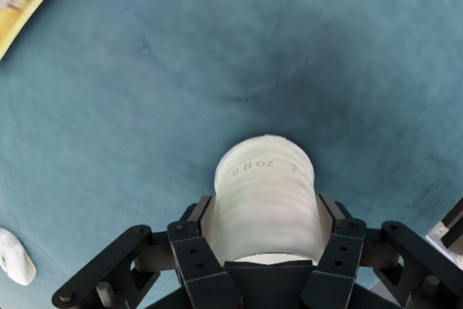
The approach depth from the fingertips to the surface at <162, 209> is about 3.8 cm.
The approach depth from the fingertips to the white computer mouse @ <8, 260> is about 2.6 cm.
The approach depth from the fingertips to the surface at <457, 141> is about 2.7 cm.
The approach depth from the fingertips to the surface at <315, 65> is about 0.9 cm.
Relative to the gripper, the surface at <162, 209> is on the left.
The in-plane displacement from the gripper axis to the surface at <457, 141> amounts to 15.8 cm to the right and 4.0 cm up.
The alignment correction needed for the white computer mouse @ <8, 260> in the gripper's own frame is 32.8 cm to the left and 10.9 cm down.
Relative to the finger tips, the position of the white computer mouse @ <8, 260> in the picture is lower.
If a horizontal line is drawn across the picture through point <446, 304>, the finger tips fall above it.
